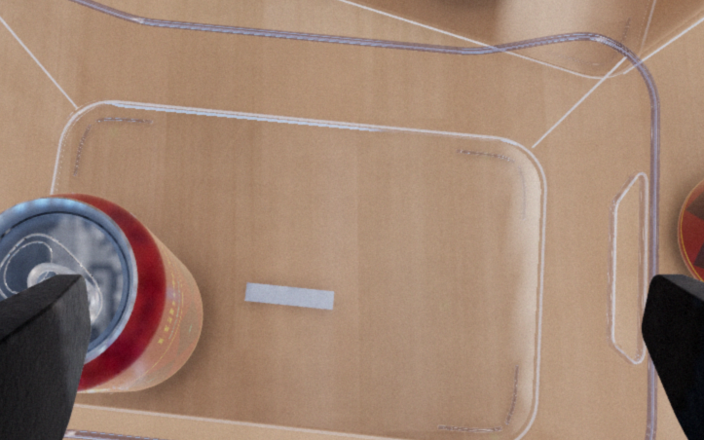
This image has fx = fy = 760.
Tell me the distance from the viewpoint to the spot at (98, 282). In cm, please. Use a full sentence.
The spot at (98, 282) sits 23.0 centimetres from the camera.
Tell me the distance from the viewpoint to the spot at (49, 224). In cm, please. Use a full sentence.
The spot at (49, 224) sits 23.3 centimetres from the camera.
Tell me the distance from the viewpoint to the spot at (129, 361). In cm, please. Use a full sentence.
The spot at (129, 361) sits 23.7 centimetres from the camera.
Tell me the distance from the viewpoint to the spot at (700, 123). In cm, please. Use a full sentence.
The spot at (700, 123) sits 38.5 centimetres from the camera.
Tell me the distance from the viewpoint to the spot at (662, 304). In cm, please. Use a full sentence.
The spot at (662, 304) sits 10.8 centimetres from the camera.
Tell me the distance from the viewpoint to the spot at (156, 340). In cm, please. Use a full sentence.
The spot at (156, 340) sits 24.8 centimetres from the camera.
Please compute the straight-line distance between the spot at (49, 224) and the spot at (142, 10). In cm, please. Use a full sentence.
The estimated distance from the spot at (142, 10) to the spot at (49, 224) is 18.4 centimetres.
